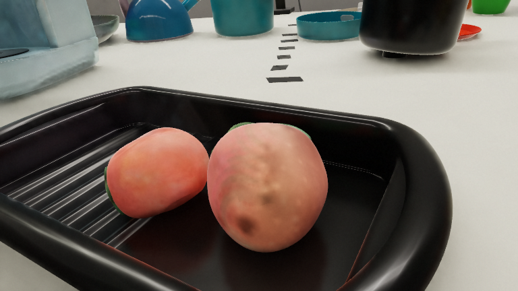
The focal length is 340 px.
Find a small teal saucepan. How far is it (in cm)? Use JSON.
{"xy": [312, 25], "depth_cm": 51.0}
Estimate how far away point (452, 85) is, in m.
0.310
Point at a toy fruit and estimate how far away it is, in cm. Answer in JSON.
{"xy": [262, 162], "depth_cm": 12.8}
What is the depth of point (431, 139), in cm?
22.7
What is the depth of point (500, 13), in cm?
59.9
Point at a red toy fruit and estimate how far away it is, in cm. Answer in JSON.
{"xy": [152, 178], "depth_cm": 15.0}
